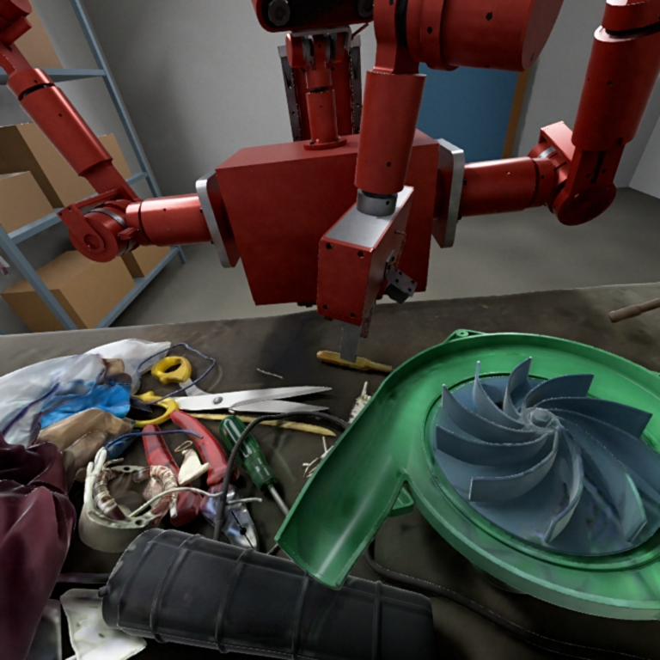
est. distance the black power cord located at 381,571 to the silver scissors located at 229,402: 9.6 inches.
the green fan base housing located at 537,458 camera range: 6.8 inches.
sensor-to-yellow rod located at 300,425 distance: 14.4 inches.
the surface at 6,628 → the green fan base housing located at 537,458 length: 12.5 inches.
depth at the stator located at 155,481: 12.0 inches.
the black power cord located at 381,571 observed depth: 9.9 inches.
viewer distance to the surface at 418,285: 21.5 inches.
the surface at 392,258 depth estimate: 13.0 inches.
